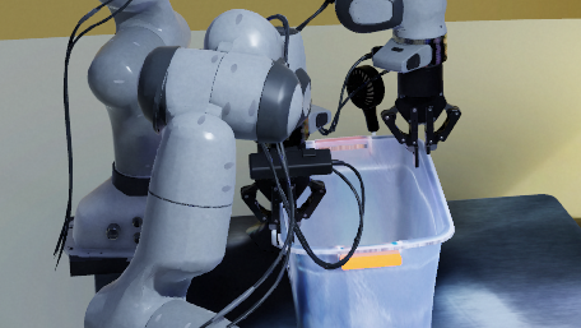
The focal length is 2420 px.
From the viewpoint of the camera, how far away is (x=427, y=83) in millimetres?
3899

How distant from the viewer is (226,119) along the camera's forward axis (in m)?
3.120

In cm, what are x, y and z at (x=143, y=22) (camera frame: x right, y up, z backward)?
(-24.2, 23.3, -398.6)

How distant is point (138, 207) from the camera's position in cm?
405.6

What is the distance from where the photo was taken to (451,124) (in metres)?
3.950

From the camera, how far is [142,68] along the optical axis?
3.150m

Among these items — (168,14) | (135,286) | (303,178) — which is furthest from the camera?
(168,14)

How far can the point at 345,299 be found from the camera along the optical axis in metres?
3.744

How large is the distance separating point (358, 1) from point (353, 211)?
1.316ft

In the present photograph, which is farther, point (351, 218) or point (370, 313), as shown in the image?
point (351, 218)

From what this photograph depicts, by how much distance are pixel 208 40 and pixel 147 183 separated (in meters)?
0.865

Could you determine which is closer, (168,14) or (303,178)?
(303,178)

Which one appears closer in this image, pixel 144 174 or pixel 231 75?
pixel 231 75

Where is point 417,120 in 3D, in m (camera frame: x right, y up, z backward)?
(0.206, 0.071, -3.938)

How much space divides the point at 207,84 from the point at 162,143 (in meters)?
0.100

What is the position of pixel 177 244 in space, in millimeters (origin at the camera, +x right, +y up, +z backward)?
(-143, -102, -3071)

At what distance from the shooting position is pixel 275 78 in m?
3.118

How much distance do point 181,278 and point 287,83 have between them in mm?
286

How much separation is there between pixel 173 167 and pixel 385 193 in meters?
1.044

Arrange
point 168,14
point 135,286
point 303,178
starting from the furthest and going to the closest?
point 168,14, point 303,178, point 135,286

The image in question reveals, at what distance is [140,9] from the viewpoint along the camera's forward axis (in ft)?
12.994

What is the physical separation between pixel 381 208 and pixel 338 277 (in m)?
0.366

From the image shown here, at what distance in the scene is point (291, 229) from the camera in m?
3.159
